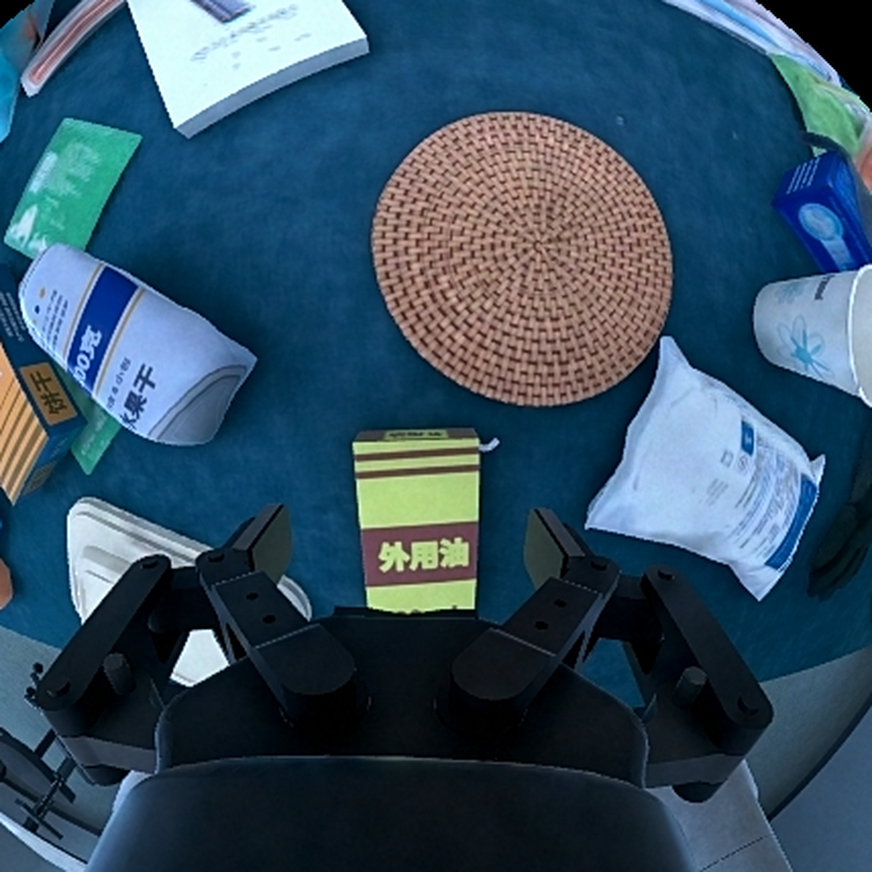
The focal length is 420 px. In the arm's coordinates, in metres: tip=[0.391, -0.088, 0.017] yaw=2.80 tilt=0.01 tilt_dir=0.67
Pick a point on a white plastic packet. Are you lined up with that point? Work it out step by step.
White plastic packet: pixel (687, 451)
Going straight down, the gripper lands at: (410, 482)
Offset right in the picture ≈ 0.144 m
Offset up in the picture ≈ 0.022 m
Picture right, in the arm's axes = (cos(yaw), sin(yaw)) = (cos(2.80), sin(2.80)) = (-0.942, 0.335)
Picture up, in the arm's axes = (-sin(yaw), cos(yaw)) = (-0.335, -0.942)
Move = offset right × picture right + offset up × picture up = 0.144 × (-0.942, 0.335) + 0.022 × (-0.335, -0.942) = (-0.143, 0.028) m
Goal = tip + move = (0.391, -0.088) + (-0.143, 0.028) = (0.248, -0.060) m
Distance to move = √((-0.143)² + 0.028²) = 0.146 m
Lined up (within 0.02 m)? 0.146 ≥ 0.02, so no
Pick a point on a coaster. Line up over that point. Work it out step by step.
Coaster: pixel (547, 261)
Going straight down, the gripper lands at: (410, 482)
Offset right in the picture ≈ 0.064 m
Offset up in the picture ≈ 0.109 m
Picture right, in the arm's axes = (cos(yaw), sin(yaw)) = (cos(2.80), sin(2.80)) = (-0.942, 0.335)
Picture up, in the arm's axes = (-sin(yaw), cos(yaw)) = (-0.335, -0.942)
Move = offset right × picture right + offset up × picture up = 0.064 × (-0.942, 0.335) + 0.109 × (-0.335, -0.942) = (-0.097, -0.081) m
Goal = tip + move = (0.391, -0.088) + (-0.097, -0.081) = (0.294, -0.169) m
Distance to move = √((-0.097)² + (-0.081)²) = 0.126 m
Lined up to begin with (within 0.02 m)? 0.126 ≥ 0.02, so no
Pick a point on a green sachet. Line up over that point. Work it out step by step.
Green sachet: pixel (90, 168)
Going straight down, the gripper lands at: (410, 482)
Offset right in the picture ≈ -0.196 m
Offset up in the picture ≈ 0.195 m
Picture right, in the arm's axes = (cos(yaw), sin(yaw)) = (cos(2.80), sin(2.80)) = (-0.942, 0.335)
Picture up, in the arm's axes = (-sin(yaw), cos(yaw)) = (-0.335, -0.942)
Move = offset right × picture right + offset up × picture up = -0.196 × (-0.942, 0.335) + 0.195 × (-0.335, -0.942) = (0.119, -0.249) m
Goal = tip + move = (0.391, -0.088) + (0.119, -0.249) = (0.510, -0.337) m
Distance to move = √(0.119² + (-0.249)²) = 0.276 m
Lined up to begin with (within 0.02 m)? 0.276 ≥ 0.02, so no
